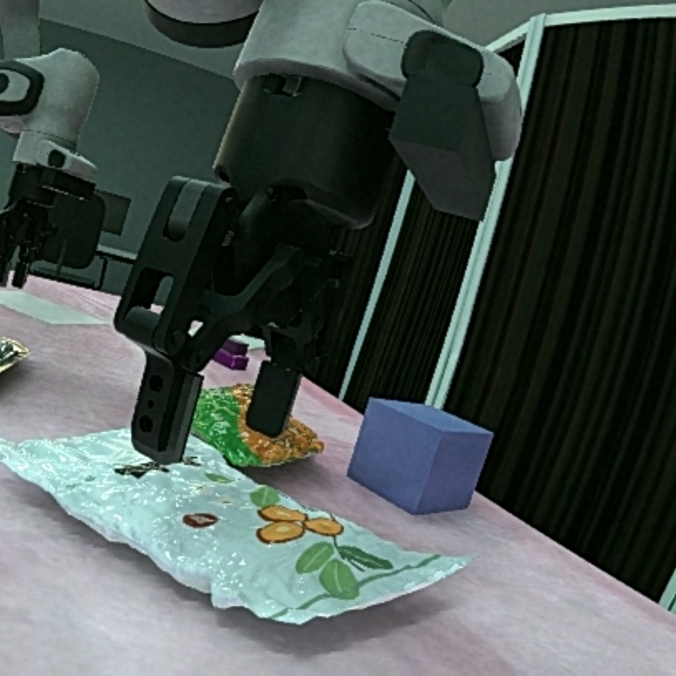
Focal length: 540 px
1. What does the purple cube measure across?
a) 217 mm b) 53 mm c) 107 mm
c)
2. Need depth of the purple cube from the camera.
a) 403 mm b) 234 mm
a)
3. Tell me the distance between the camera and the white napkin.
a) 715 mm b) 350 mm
a)
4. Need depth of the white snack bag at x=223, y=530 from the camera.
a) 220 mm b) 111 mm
a)
